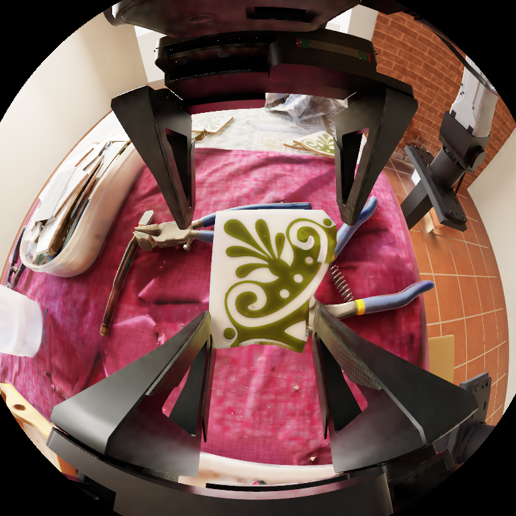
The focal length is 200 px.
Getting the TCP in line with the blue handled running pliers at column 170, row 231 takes 89 mm left and 8 mm up.
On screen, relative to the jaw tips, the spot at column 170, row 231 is higher.
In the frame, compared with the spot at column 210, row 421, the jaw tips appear higher.
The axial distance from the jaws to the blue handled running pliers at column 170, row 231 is 110 mm.
